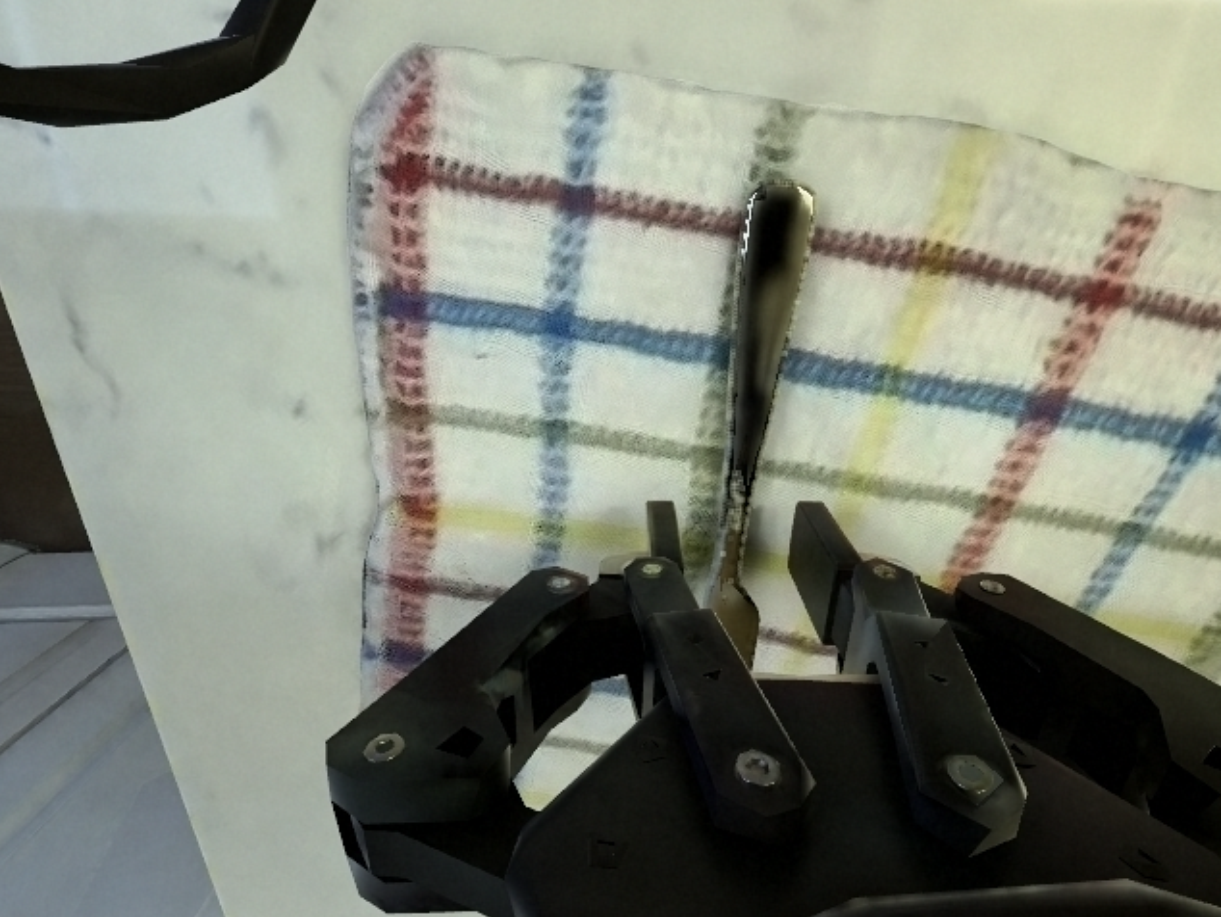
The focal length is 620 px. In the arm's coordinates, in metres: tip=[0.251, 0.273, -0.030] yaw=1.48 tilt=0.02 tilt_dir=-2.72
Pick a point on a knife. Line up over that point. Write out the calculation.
Knife: at (761, 353)
Going straight down, the gripper lands at: (728, 520)
Offset right in the image ≈ 0.004 m
Offset up in the image ≈ 0.048 m
Image right, in the arm's axes = (cos(yaw), sin(yaw)) = (cos(1.48), sin(1.48)) = (0.091, 0.996)
Image up, in the arm's axes = (-sin(yaw), cos(yaw)) = (-0.996, 0.091)
Move = offset right * image right + offset up * image up = 0.004 * (0.091, 0.996) + 0.048 * (-0.996, 0.091) = (-0.047, 0.008) m
Target = tip + move = (0.251, 0.273) + (-0.047, 0.008) = (0.204, 0.281) m
Length of the move = sqrt((-0.047)^2 + 0.008^2) = 0.048 m
Lined up to begin with (within 0.02 m)? 0.048 >= 0.02, so no
